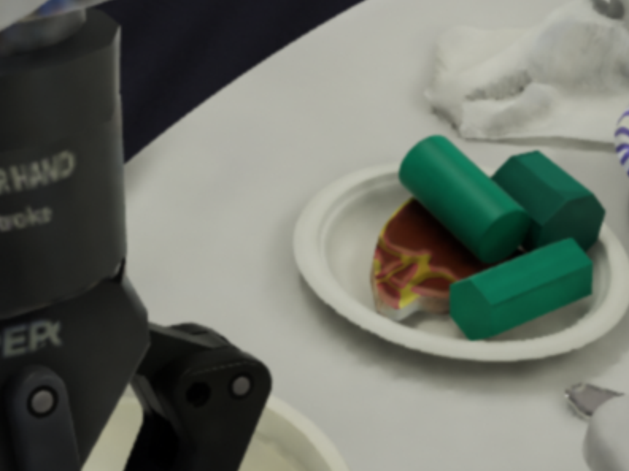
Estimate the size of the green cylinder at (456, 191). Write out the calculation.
Actual size ≈ 6.6 cm
Edges: (411, 147), (516, 248)
Apparent size = √((516 - 411)² + (248 - 147)²) = 146 px
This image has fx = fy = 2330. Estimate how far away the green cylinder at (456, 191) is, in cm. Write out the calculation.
Distance from the camera = focal length × actual size / apparent size = 2330 × 6.6 / 146 = 105.3 cm
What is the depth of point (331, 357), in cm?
99.5
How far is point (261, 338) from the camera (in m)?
1.001
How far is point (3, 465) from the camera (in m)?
0.471
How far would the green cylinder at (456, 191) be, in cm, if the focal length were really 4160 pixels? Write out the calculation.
Distance from the camera = focal length × actual size / apparent size = 4160 × 6.6 / 146 = 188.1 cm
